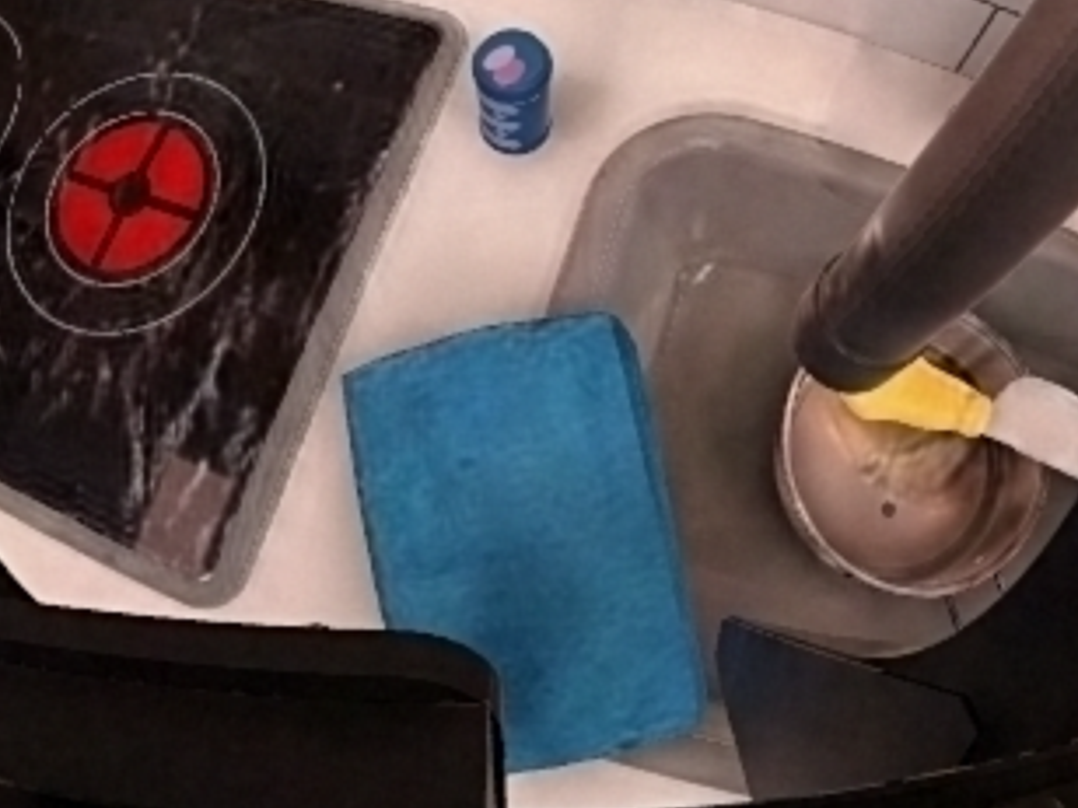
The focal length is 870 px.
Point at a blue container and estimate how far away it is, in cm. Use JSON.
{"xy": [505, 124], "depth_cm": 23.8}
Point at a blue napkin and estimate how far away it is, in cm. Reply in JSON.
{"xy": [509, 568], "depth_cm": 19.8}
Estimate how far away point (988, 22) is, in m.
0.232
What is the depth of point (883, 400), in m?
0.266
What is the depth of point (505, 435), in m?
0.209
